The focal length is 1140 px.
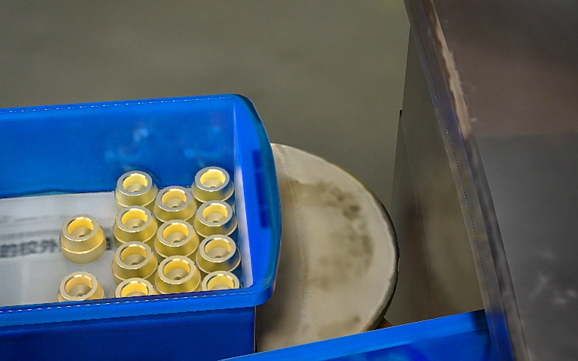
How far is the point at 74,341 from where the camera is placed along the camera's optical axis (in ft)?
2.909

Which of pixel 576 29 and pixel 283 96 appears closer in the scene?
pixel 576 29

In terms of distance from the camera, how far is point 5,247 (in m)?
1.026

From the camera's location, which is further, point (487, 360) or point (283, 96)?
point (283, 96)

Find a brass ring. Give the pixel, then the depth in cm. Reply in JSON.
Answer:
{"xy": [79, 235], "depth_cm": 101.9}

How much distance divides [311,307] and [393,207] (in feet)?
0.783

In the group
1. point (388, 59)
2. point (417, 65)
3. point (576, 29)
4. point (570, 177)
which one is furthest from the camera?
point (388, 59)

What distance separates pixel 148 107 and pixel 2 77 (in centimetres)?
91.6

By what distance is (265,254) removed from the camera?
2.905 ft

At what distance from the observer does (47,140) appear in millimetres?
1030

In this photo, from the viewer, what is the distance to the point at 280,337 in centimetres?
96.4

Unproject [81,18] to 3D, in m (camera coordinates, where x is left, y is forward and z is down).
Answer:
(0.358, 1.972, -0.280)

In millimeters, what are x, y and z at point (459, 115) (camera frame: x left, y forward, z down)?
(-103, 689, -39)

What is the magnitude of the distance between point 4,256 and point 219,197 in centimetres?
19.8

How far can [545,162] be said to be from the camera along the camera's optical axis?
0.657m

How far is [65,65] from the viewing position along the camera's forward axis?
1880 millimetres

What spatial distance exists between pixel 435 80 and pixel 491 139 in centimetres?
9.2

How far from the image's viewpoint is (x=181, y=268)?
988 mm
